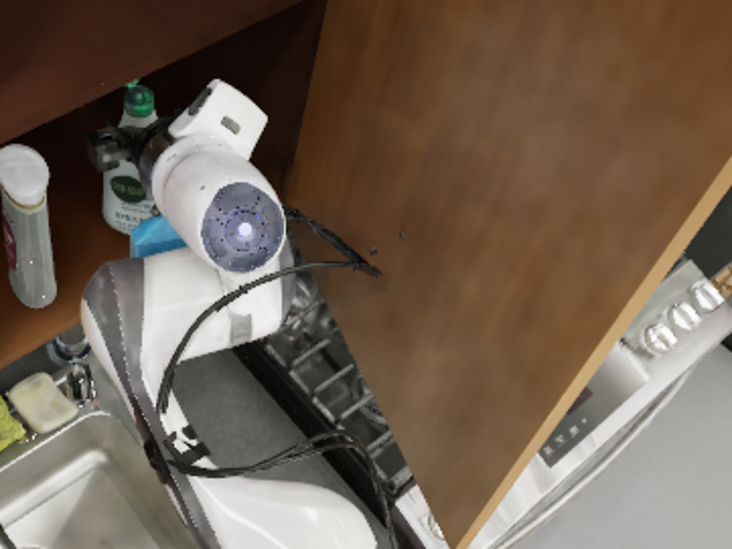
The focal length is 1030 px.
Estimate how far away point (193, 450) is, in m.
0.827
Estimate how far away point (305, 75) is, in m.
1.149
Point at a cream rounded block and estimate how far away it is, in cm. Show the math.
Pixel: (41, 406)
Edges: (24, 419), (58, 388)
Span in the image = sqrt((58 - 24)**2 + (419 - 388)**2) = 46 px
Actual span ~ 7.2 cm
Depth = focal length * actual span / span in the image = 1030 * 7.2 / 46 = 161.2 cm
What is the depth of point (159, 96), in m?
1.408
